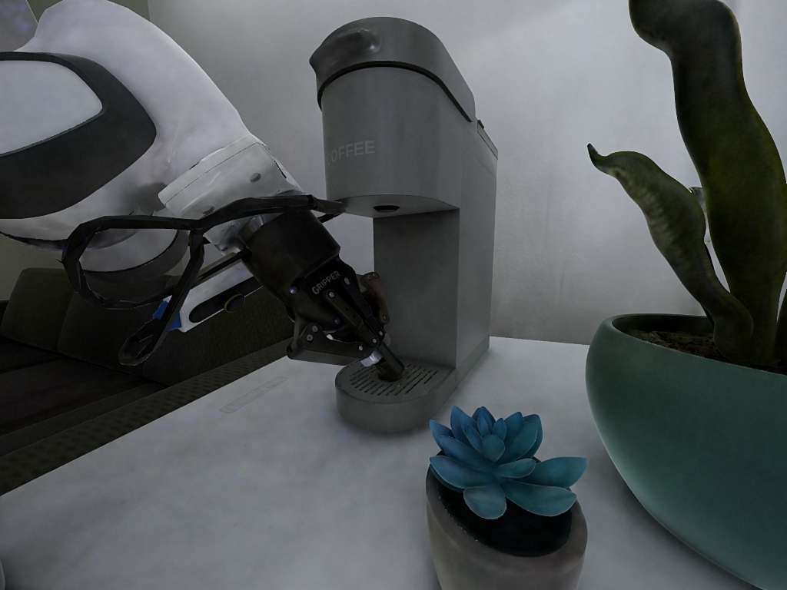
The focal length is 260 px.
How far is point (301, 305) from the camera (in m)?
0.21
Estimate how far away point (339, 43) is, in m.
0.17
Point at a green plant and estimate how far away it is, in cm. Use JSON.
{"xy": [718, 494], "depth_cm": 10.7}
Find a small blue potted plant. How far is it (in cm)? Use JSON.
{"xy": [508, 506], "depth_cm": 10.3}
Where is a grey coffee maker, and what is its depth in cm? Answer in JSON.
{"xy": [371, 111], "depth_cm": 18.2}
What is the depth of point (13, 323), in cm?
115.2
